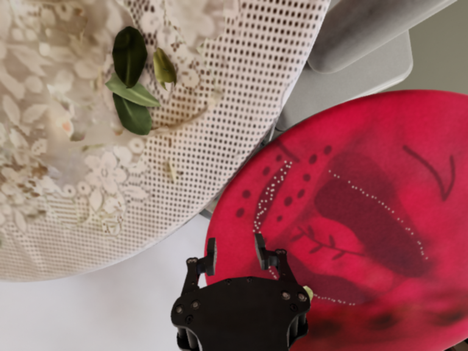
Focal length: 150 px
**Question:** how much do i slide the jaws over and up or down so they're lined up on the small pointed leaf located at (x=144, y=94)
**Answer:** 0.108 m left and 0.161 m up to line up with the small pointed leaf located at (x=144, y=94).

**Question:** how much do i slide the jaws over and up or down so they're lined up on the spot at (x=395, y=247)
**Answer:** 0.247 m right and 0.051 m down to line up with the spot at (x=395, y=247).

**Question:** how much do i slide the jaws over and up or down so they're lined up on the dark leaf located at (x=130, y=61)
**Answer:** 0.116 m left and 0.194 m up to line up with the dark leaf located at (x=130, y=61).

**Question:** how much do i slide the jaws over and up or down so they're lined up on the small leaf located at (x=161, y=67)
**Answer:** 0.083 m left and 0.191 m up to line up with the small leaf located at (x=161, y=67).

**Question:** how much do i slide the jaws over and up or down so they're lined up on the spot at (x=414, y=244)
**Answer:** 0.273 m right and 0.046 m down to line up with the spot at (x=414, y=244).

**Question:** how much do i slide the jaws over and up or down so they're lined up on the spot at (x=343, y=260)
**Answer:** 0.174 m right and 0.078 m down to line up with the spot at (x=343, y=260).

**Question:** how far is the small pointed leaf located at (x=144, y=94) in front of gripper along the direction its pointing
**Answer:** 0.073 m from the fingertips.

